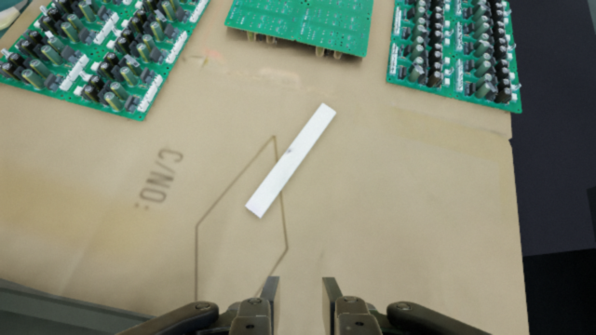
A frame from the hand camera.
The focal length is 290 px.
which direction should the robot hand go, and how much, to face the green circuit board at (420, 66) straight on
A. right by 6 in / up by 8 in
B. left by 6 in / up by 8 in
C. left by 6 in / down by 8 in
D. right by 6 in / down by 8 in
A.
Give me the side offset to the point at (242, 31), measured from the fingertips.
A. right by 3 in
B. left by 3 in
B.
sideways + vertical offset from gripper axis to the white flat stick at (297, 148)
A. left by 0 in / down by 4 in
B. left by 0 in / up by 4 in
B.
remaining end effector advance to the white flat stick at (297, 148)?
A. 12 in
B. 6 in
B.
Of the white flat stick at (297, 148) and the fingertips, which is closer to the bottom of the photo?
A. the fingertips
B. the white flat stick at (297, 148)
A.
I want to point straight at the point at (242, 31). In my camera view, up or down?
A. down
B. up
B.
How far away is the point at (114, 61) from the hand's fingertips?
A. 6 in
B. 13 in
B.
